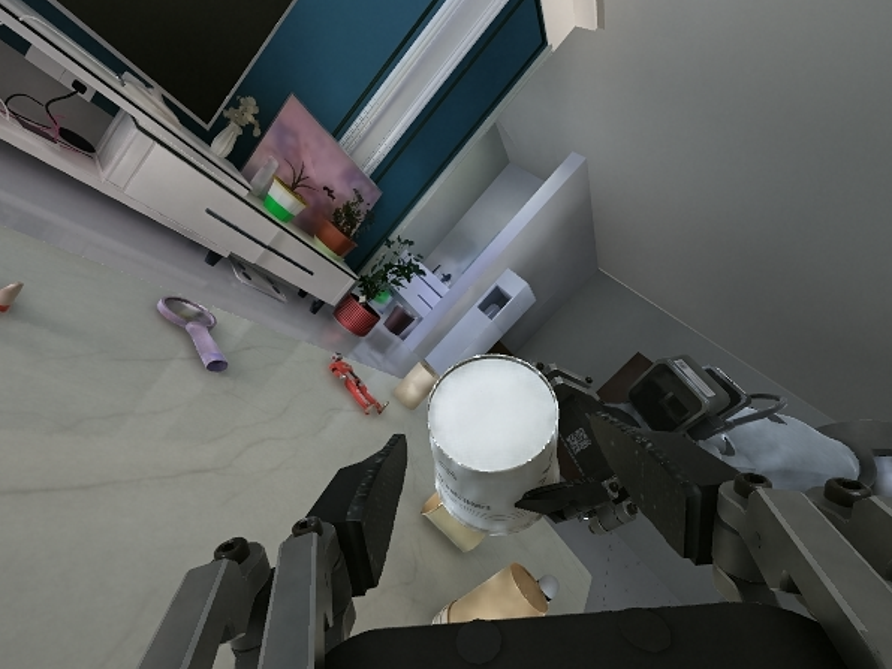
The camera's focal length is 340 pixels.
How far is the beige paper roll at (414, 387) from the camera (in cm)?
88.0
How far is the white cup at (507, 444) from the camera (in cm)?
13.3
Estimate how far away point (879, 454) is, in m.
0.434
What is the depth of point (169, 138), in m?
1.337
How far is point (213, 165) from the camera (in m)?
1.469
